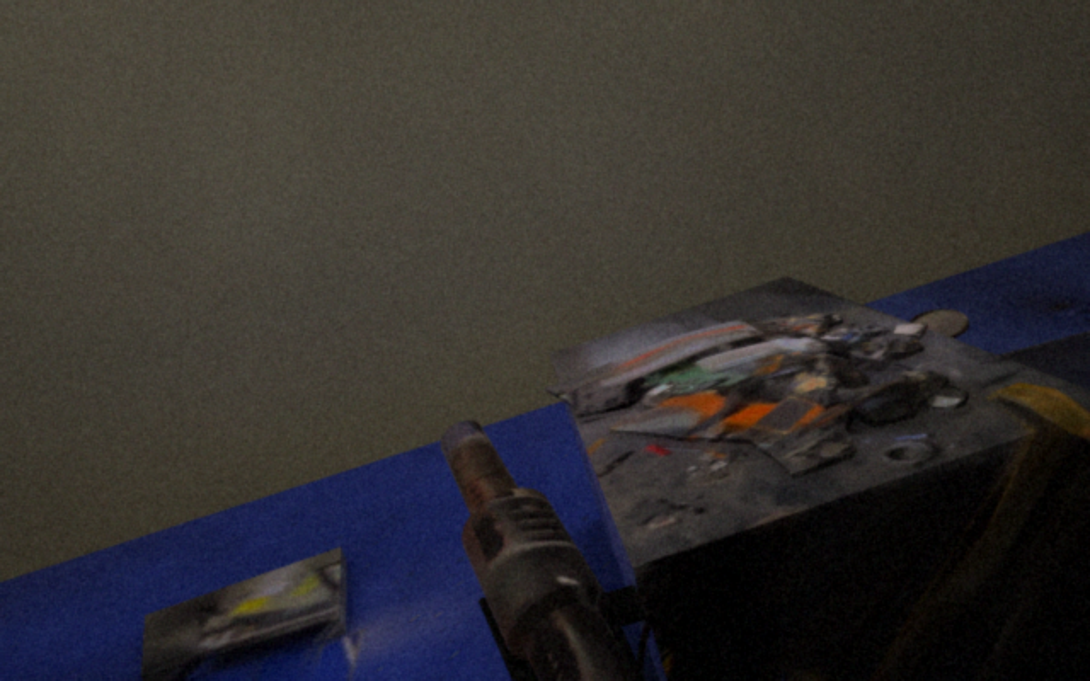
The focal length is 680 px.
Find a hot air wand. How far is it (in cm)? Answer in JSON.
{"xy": [564, 620], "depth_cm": 23.0}
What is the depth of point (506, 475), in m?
0.29
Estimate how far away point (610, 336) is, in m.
0.49
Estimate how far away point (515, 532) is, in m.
0.26
